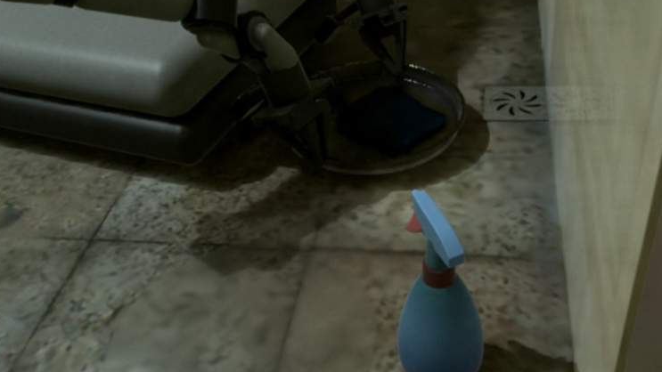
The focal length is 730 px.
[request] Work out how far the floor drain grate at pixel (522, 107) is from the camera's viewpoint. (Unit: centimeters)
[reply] The floor drain grate at pixel (522, 107) sits 111.6 centimetres from the camera.
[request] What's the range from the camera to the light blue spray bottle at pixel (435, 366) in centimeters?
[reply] Relative to the camera, the light blue spray bottle at pixel (435, 366) sits at a depth of 68.0 centimetres.
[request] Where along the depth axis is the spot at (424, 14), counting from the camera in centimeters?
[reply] The distance from the camera to the spot at (424, 14) is 139.0 centimetres.
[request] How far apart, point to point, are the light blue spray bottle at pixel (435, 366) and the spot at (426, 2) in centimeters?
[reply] Going straight from the light blue spray bottle at pixel (435, 366) to the spot at (426, 2) covers 92.2 centimetres.
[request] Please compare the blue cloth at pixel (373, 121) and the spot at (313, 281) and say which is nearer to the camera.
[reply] Of the blue cloth at pixel (373, 121) and the spot at (313, 281), the one in front from the camera's view is the spot at (313, 281).
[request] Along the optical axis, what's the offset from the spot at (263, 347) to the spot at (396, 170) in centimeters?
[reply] The extra depth of the spot at (396, 170) over the spot at (263, 347) is 18.6 centimetres.
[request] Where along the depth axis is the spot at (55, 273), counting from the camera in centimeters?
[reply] The distance from the camera to the spot at (55, 273) is 92.0 centimetres.
